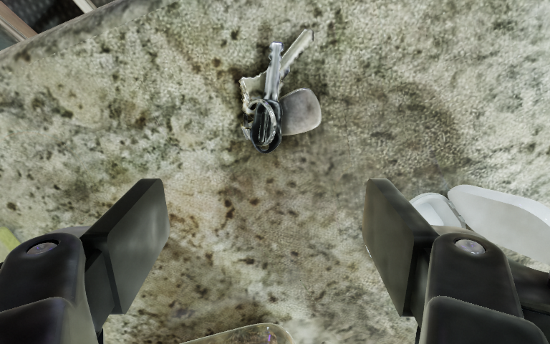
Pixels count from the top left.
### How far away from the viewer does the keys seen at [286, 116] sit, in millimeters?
Close to 185 mm.

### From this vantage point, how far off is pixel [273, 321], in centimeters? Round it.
Looks like 25 cm.

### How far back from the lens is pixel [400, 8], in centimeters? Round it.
17 cm.

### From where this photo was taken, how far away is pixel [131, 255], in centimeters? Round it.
Approximately 8 cm.

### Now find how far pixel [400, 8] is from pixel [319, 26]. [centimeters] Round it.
It's about 4 cm.

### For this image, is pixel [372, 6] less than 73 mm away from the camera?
Nope.

